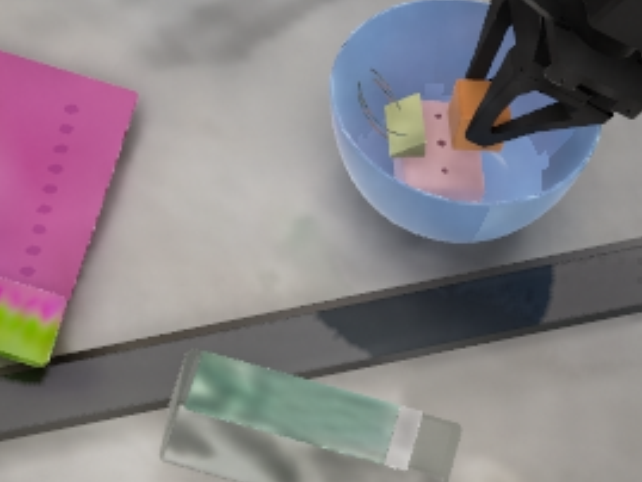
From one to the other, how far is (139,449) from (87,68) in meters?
0.263

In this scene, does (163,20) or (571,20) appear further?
(163,20)

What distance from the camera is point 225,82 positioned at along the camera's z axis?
2.408 m

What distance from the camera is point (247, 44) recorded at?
2.428m

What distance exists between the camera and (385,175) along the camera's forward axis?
7.504 ft

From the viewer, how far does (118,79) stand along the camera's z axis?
2397 millimetres

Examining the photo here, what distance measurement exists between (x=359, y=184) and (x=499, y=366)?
12.4 centimetres

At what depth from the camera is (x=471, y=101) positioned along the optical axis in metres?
2.313

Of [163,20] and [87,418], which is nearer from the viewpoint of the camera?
[87,418]

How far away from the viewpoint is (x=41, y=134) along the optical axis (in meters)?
2.352

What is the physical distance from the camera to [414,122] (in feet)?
7.719

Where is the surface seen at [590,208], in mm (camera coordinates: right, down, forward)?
(149, -18, 2388)

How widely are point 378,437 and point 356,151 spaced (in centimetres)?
17.5

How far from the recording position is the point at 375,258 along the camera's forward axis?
234.2 centimetres

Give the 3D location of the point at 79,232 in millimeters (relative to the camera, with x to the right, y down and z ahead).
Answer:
(-129, -4, 2316)

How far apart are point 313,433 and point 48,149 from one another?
25.4 centimetres
